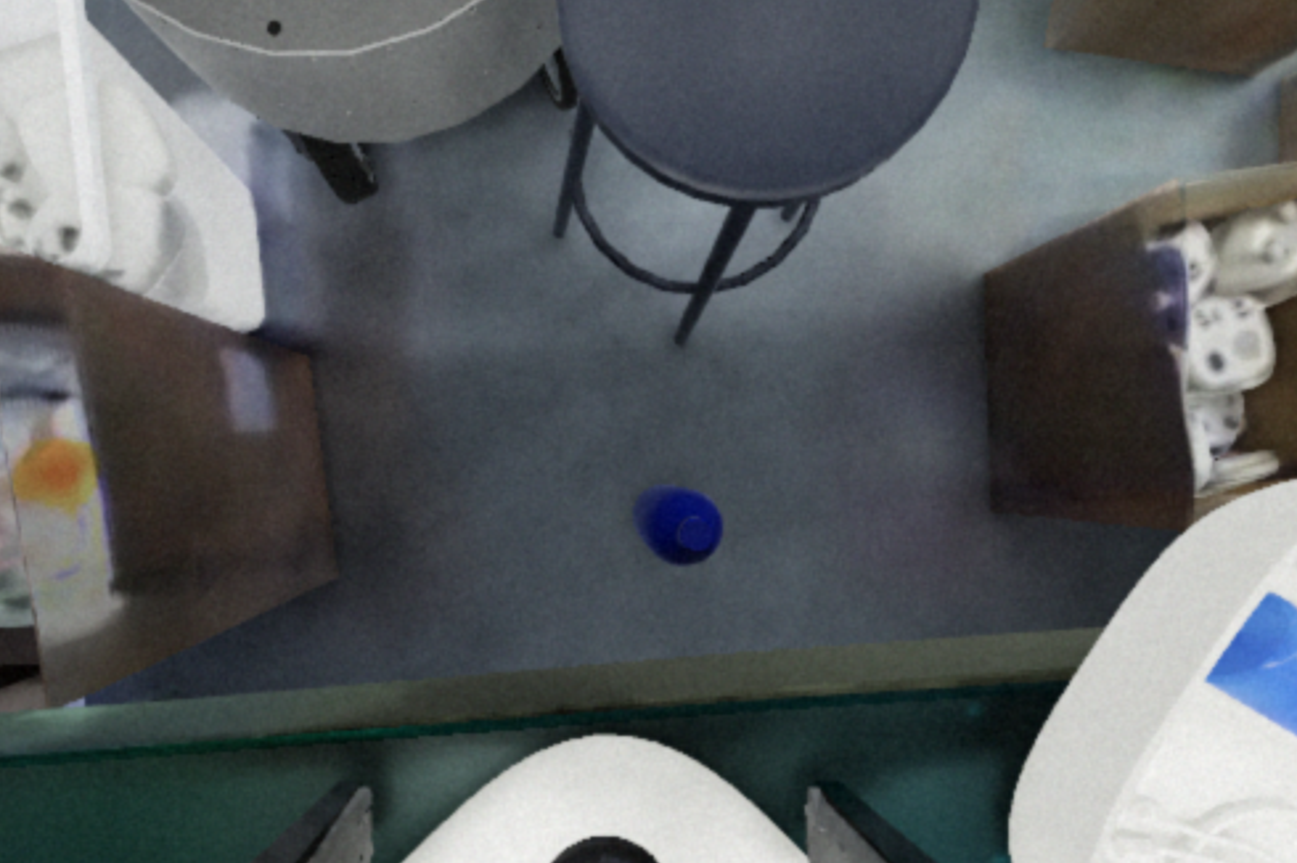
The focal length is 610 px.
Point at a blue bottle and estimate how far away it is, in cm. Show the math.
Position in the image: (655, 530)
Endpoints: (677, 487), (677, 566)
Size in the image = 566 - 487 = 79 px
Physical size ≈ 9.0 cm
Depth = focal length × physical size / size in the image = 610 × 9.0 / 79 = 69.5 cm
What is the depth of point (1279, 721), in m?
0.107
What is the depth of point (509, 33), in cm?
57.4
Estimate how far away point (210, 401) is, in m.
0.618
